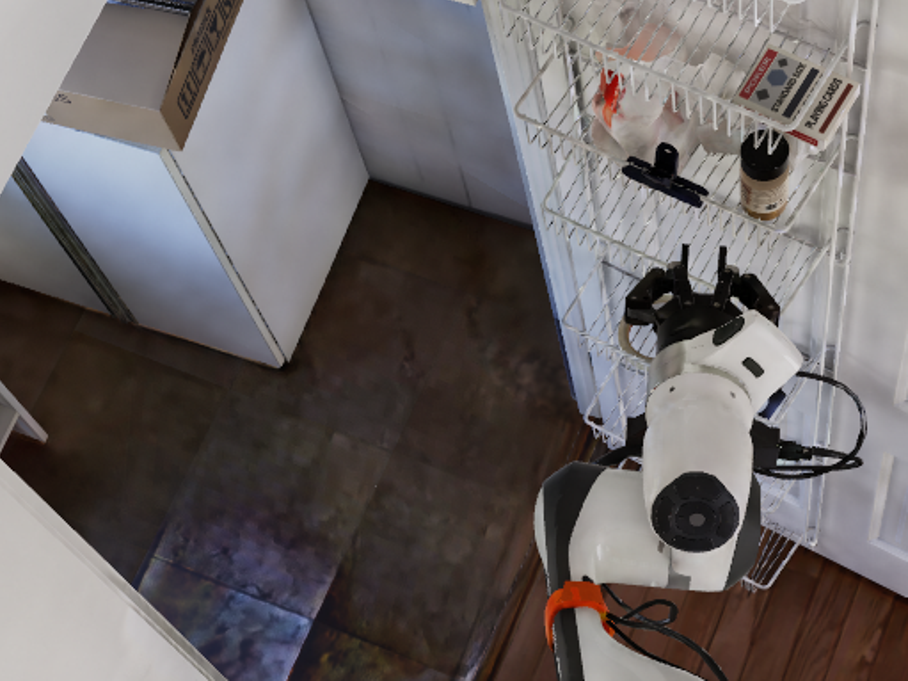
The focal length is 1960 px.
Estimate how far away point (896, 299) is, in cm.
206.2
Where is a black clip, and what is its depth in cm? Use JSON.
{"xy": [661, 169], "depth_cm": 180.8}
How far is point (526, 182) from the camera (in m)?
2.491
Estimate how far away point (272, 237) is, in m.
3.064
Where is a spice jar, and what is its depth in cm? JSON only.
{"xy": [759, 192], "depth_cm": 180.2}
